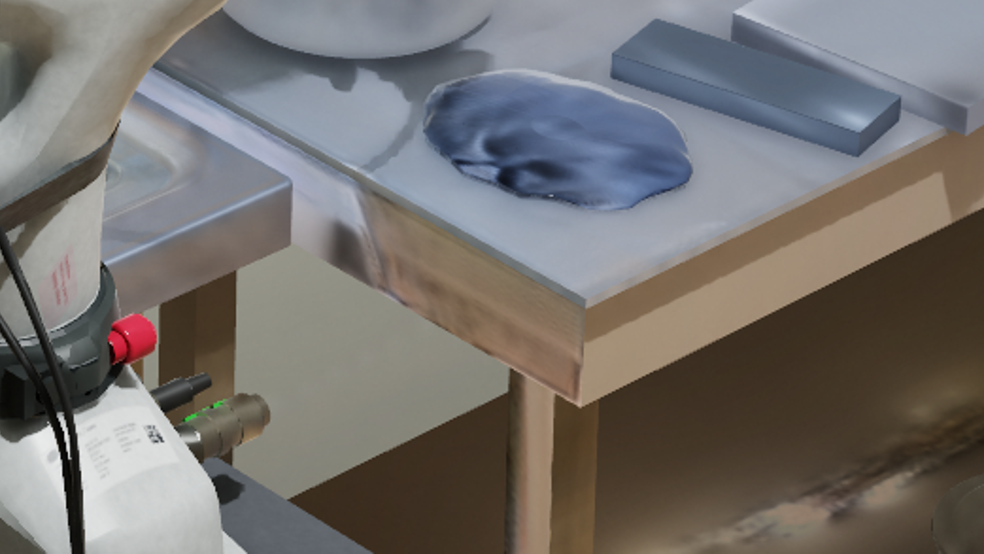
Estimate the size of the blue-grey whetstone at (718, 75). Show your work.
True size ≈ 16.0 cm
Endpoints: (622, 45), (889, 129)
Apparent size = √((889 - 622)² + (129 - 45)²) = 280 px
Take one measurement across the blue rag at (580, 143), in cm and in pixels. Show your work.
True size ≈ 16.0 cm
Endpoints: (423, 104), (693, 171)
Apparent size = √((693 - 423)² + (171 - 104)²) = 278 px
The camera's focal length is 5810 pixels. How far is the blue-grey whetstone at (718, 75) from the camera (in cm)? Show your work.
Depth = focal length · true size / apparent size = 5810 · 16.0 / 280 = 332.0 cm
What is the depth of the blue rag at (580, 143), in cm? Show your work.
Depth = focal length · true size / apparent size = 5810 · 16.0 / 278 = 334.4 cm
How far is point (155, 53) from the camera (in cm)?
269.5
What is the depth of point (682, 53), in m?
3.240
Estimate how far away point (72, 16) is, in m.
2.657
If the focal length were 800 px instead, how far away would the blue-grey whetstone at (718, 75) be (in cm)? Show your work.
Depth = focal length · true size / apparent size = 800 · 16.0 / 280 = 45.7 cm
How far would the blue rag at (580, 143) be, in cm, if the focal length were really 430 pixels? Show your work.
Depth = focal length · true size / apparent size = 430 · 16.0 / 278 = 24.7 cm
